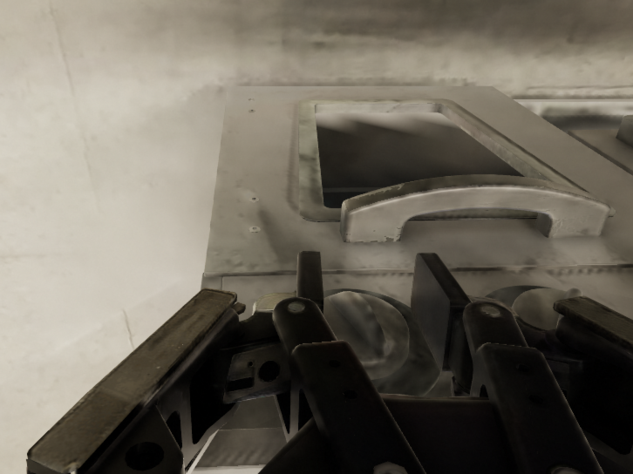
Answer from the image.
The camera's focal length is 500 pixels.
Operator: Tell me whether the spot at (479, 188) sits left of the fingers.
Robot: no
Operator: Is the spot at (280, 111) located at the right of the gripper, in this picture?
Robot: no
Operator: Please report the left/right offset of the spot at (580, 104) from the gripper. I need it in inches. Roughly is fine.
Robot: 10 in to the right to line up with the spot at (580, 104).
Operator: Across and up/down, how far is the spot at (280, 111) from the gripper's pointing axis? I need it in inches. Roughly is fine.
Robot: To line the gripper up with the spot at (280, 111) in its own frame, it should move 1 in to the left and 1 in up.
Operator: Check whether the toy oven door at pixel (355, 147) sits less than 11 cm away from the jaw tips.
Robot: no
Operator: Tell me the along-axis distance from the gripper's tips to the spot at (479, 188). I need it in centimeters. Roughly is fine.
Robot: Looks like 6 cm.
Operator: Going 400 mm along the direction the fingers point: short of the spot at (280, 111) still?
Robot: no
